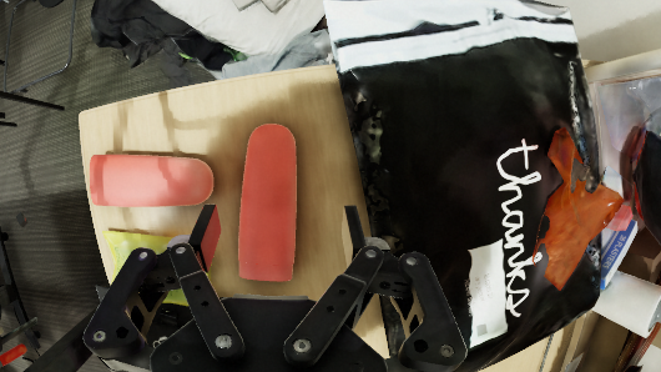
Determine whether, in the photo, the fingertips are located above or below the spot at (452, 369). above
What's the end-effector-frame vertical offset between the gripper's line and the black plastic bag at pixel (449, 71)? up by 7.8 centimetres
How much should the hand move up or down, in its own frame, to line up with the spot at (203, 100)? up by 5.2 centimetres
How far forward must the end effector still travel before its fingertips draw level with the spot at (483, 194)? ~3.0 centimetres
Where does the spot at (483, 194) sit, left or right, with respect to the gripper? right
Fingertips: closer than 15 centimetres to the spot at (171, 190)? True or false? true
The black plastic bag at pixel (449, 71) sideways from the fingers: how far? right by 13.0 centimetres
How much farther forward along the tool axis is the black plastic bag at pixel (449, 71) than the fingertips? ~6.8 centimetres
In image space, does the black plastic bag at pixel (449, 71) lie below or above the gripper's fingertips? above
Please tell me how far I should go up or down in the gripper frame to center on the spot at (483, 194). down by 1.2 centimetres
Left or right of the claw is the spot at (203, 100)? left
